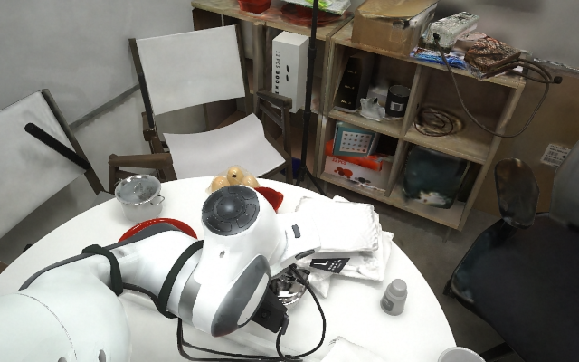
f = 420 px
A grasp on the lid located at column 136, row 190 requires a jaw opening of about 99 mm.
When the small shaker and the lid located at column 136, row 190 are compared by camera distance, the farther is the lid.
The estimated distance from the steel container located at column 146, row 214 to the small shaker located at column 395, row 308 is 570 mm.
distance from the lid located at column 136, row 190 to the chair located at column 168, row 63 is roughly 921 mm
